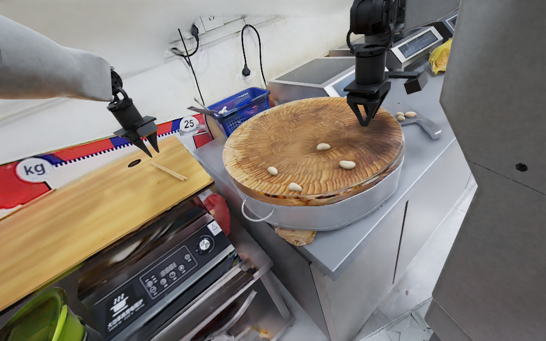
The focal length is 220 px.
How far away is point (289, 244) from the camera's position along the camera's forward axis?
1.804 feet

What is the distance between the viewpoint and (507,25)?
0.16 m

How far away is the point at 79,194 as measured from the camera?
28.91 inches

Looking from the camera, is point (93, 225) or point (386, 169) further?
point (93, 225)

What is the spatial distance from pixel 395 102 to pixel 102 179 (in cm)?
114.8

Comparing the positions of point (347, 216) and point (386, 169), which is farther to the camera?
point (347, 216)

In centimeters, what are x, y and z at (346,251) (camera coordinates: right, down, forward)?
(15.4, 16.8, 45.8)

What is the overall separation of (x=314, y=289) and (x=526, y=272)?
460 mm

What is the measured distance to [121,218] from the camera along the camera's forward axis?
1.882ft

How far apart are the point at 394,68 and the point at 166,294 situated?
1.27 metres

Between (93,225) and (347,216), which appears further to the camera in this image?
(93,225)

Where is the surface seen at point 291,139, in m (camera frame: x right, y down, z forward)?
(0.053, -0.085, 0.610)

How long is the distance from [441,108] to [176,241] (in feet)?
3.25

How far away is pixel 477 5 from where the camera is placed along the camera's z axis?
16.7 cm

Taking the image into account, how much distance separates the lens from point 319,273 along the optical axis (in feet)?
1.58

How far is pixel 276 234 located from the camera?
60.1 centimetres

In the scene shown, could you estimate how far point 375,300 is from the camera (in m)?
0.85
